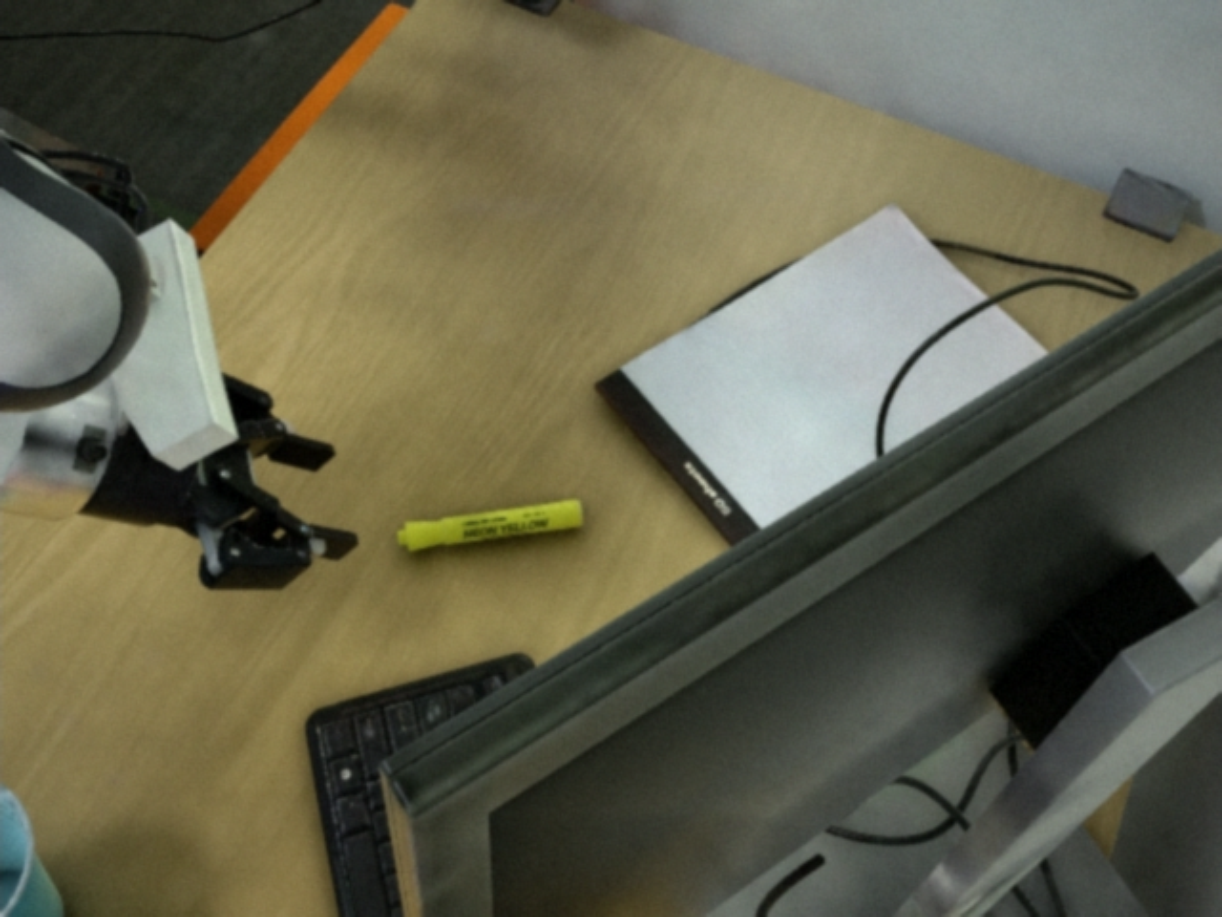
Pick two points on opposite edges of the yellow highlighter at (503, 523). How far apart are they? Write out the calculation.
Physical span: about 9.3 cm
Opposite edges: (441, 532), (582, 512)
Apparent span = sqrt((582 - 441)^2 + (532 - 512)^2) = 142 px
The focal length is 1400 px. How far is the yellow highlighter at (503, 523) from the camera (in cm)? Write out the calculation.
Depth = focal length * physical span / apparent span = 1400 * 9.3 / 142 = 91.7 cm
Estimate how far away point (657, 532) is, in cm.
93.5
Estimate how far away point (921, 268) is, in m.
1.056
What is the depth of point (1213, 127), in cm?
107.7
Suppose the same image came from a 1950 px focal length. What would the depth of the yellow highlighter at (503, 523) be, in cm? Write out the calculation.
Depth = focal length * physical span / apparent span = 1950 * 9.3 / 142 = 127.7 cm
